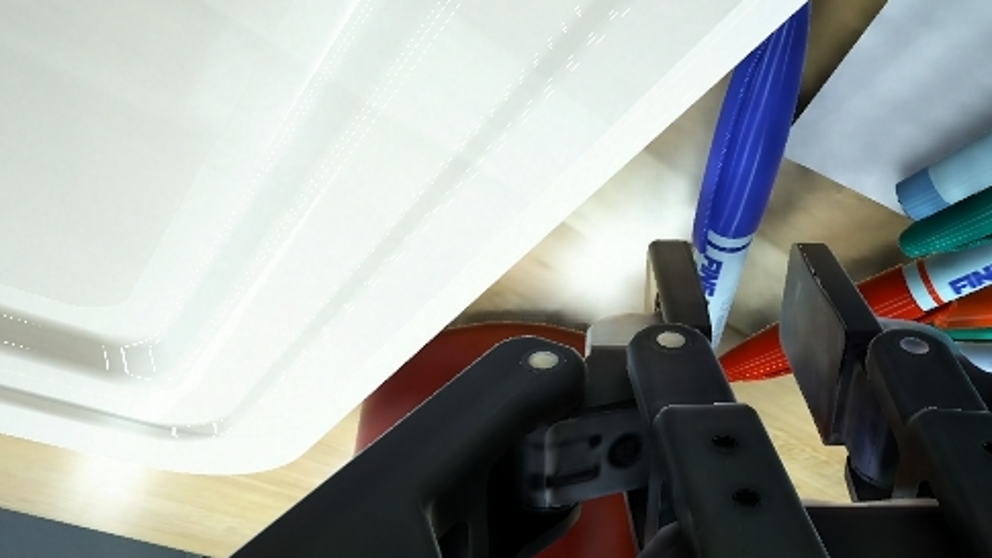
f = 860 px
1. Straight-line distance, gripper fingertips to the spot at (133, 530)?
approx. 27.1 cm
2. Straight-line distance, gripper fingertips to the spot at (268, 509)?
approx. 21.8 cm
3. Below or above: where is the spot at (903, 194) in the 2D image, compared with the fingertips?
above
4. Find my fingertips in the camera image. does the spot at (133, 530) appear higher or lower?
lower
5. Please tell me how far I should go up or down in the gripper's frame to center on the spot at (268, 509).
down 13.6 cm
